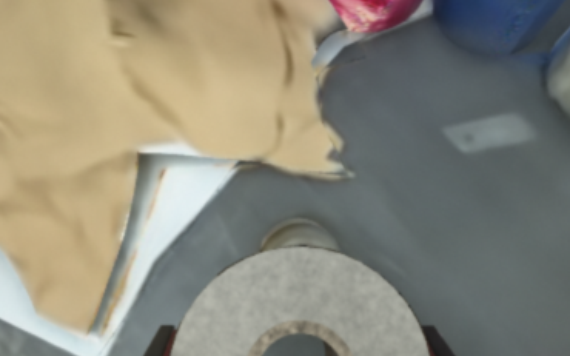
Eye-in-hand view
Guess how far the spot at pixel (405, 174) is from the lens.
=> 313 mm
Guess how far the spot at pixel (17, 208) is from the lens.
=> 283 mm
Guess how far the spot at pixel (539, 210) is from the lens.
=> 309 mm
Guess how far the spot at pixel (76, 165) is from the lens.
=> 285 mm
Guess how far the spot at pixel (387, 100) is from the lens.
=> 324 mm
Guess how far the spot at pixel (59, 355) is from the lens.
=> 288 mm
